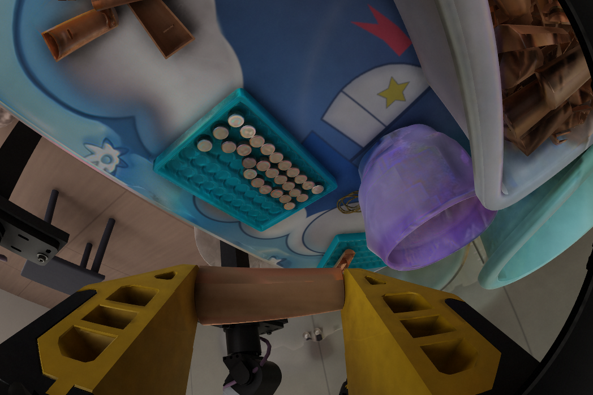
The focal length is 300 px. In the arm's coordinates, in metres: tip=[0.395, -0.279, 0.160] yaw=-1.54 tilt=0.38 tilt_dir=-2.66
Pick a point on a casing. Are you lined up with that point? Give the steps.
Casing: pixel (159, 24)
Spot straight below the gripper: (240, 78)
Gap right in the image: about -0.046 m
Gap up in the image: about 0.044 m
Image right, in the arm's axes = (cos(yaw), sin(yaw)) = (cos(-1.54), sin(-1.54)) = (0.031, -1.000)
Image up, in the arm's axes = (-sin(yaw), cos(yaw)) = (1.000, 0.031)
Move = gap right * image right + gap up * image up = -0.046 * (0.031, -1.000) + 0.044 * (1.000, 0.031) = (0.043, 0.047) m
Goal = tip + move = (0.395, -0.279) + (0.043, 0.047) = (0.438, -0.232) m
Distance to move = sqrt(0.043^2 + 0.047^2) = 0.064 m
Lined up (within 0.02 m)? 0.064 >= 0.02, so no
